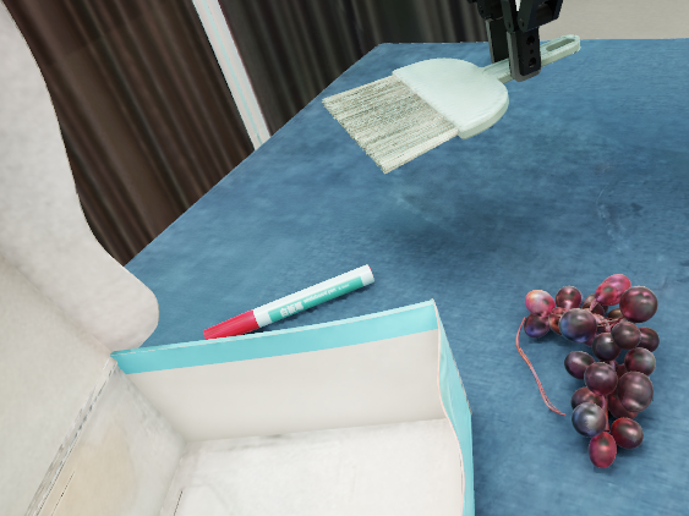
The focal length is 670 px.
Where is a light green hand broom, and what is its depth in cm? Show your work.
Pixel: (428, 114)
Endpoints: (351, 137), (510, 73)
Span in pixels = √((510 − 351)² + (137 − 73)²) = 171 px
Real span ≈ 12.4 cm
Distance from the camera = focal length × real span / span in pixels = 670 × 12.4 / 171 = 48.6 cm
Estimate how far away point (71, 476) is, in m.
0.342
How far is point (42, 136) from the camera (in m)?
0.318
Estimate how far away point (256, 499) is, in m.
0.410
